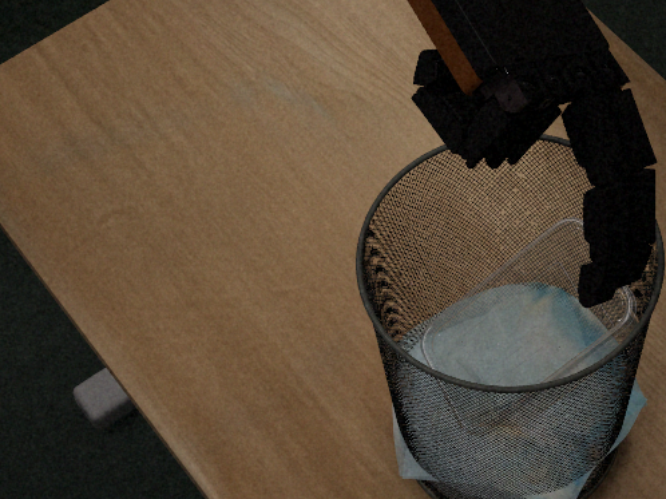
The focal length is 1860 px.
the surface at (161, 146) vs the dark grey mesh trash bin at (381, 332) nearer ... The dark grey mesh trash bin at (381, 332).
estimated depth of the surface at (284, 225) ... 5.8ft.
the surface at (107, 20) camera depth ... 6.3ft.
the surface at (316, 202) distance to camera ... 5.8ft.
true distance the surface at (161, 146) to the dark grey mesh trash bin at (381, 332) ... 1.7ft.
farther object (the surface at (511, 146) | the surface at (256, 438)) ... The surface at (256, 438).
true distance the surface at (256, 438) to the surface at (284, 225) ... 0.7ft.
